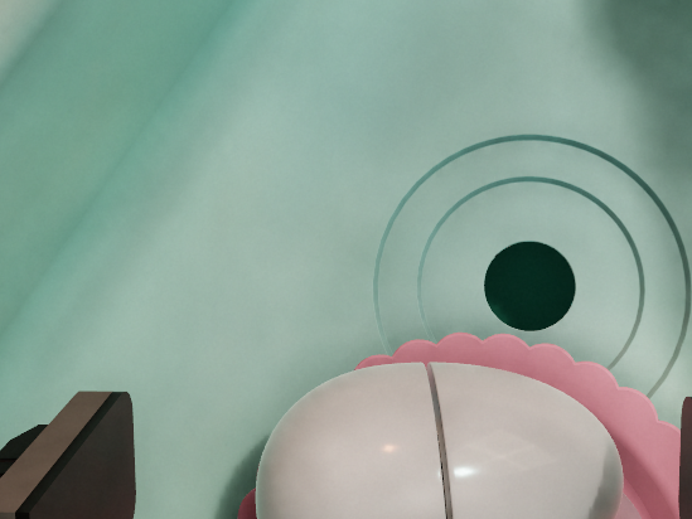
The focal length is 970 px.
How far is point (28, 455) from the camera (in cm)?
12.0
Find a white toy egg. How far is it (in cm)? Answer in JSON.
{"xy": [480, 503], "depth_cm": 14.2}
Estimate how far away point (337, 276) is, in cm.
19.5
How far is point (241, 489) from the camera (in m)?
0.184
